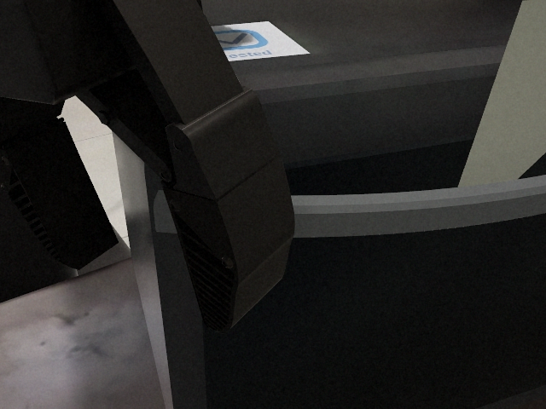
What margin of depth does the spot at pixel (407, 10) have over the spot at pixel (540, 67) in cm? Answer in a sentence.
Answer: The extra depth of the spot at pixel (407, 10) over the spot at pixel (540, 67) is 8.7 centimetres.
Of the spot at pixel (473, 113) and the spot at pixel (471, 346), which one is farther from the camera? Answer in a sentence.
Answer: Checking the spot at pixel (471, 346) against the spot at pixel (473, 113), the farther from the camera turns out to be the spot at pixel (471, 346).
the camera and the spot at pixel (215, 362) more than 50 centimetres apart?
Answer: no
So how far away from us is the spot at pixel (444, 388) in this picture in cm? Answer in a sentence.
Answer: Seen from the camera, the spot at pixel (444, 388) lies at a depth of 33.6 centimetres.
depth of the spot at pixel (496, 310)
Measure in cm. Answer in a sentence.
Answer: The spot at pixel (496, 310) has a depth from the camera of 30.2 centimetres.
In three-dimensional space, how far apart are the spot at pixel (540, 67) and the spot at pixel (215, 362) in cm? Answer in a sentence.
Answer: The distance separating the spot at pixel (540, 67) and the spot at pixel (215, 362) is roughly 18.2 centimetres.
